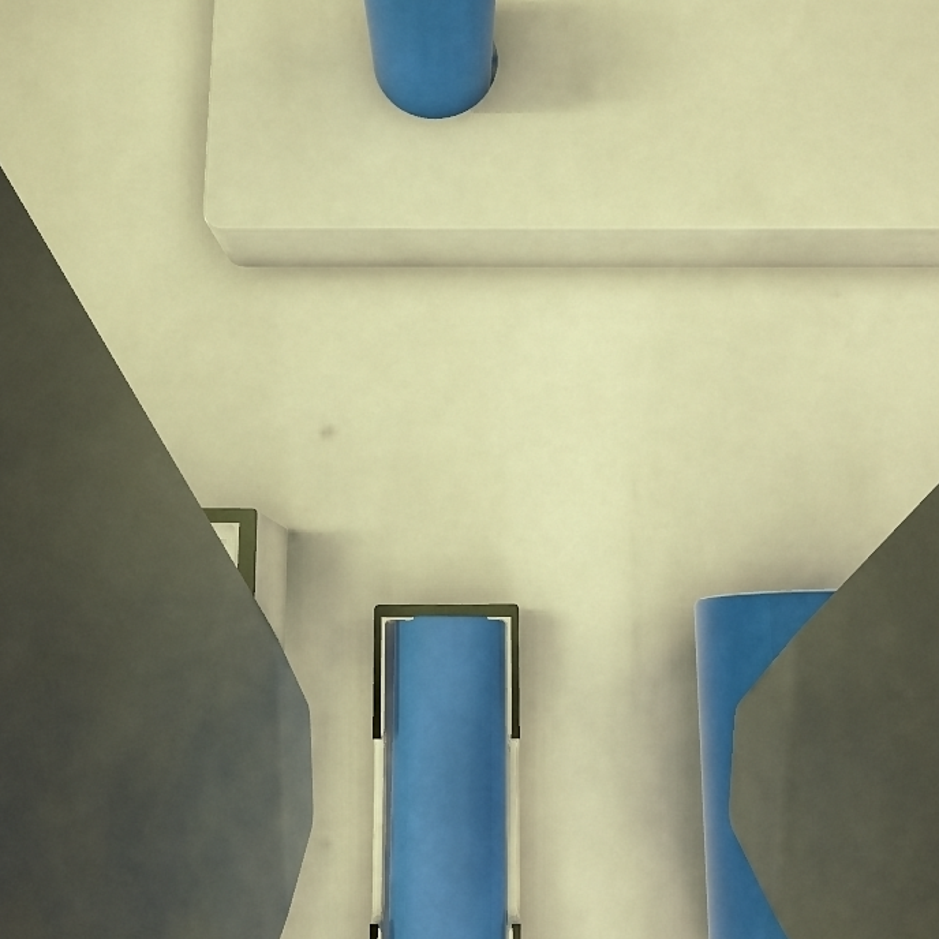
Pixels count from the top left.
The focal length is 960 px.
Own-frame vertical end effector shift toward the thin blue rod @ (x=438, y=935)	down
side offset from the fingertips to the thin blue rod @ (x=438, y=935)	left: 8 millimetres
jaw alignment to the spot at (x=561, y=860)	right: 8 millimetres, down: 33 millimetres
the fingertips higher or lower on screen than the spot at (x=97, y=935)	higher
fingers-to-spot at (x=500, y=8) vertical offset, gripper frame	up: 80 millimetres
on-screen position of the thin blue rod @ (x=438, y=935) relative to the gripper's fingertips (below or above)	below
